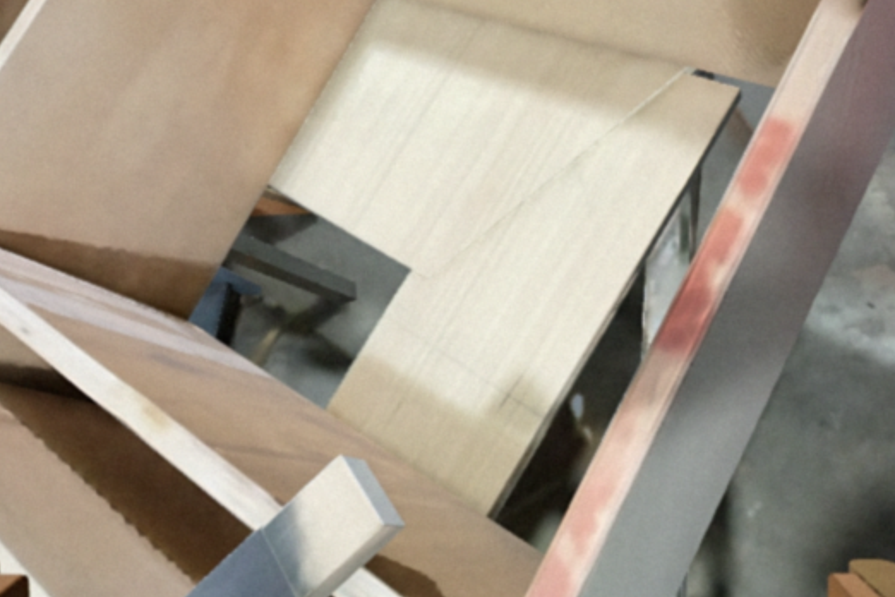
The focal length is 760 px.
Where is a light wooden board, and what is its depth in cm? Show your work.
Pixel: (393, 127)
Opposite edges: (401, 264), (540, 29)
Size in pixels = √((540 − 401)² + (264 − 29)²) = 273 px
Real size ≈ 25.9 cm
Distance from the camera = focal length × real size ÷ size in pixels = 760 × 25.9 ÷ 273 = 72.1 cm
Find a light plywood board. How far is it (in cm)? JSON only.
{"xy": [458, 407], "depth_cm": 63.0}
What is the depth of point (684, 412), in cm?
31.5
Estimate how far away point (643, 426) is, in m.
0.291
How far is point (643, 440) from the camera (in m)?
0.289
